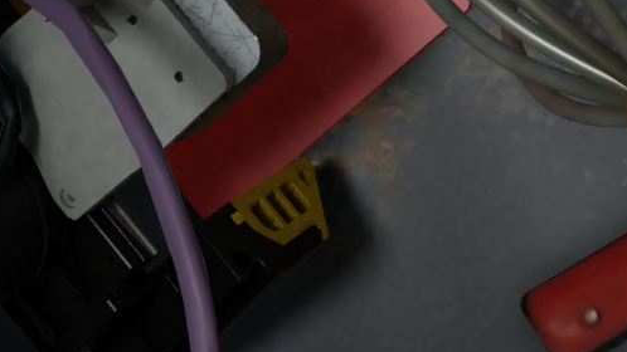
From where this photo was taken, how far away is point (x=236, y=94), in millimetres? 651
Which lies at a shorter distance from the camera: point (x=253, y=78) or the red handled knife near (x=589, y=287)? point (x=253, y=78)
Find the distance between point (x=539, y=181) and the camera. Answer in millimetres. 766
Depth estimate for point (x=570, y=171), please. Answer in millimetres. 764
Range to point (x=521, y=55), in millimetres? 617
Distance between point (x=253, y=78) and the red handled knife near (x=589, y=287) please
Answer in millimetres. 156
